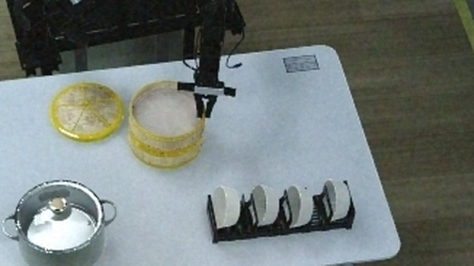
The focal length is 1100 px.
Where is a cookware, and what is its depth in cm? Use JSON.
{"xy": [39, 210], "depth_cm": 285.8}
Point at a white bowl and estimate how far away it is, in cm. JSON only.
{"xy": [223, 202], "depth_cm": 299.8}
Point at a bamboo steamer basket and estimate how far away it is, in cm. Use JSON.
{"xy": [140, 133], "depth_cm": 304.6}
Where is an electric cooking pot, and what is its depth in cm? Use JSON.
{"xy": [98, 244], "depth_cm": 288.3}
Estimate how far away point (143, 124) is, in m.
3.090
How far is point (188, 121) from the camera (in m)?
3.100
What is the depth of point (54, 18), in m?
3.489
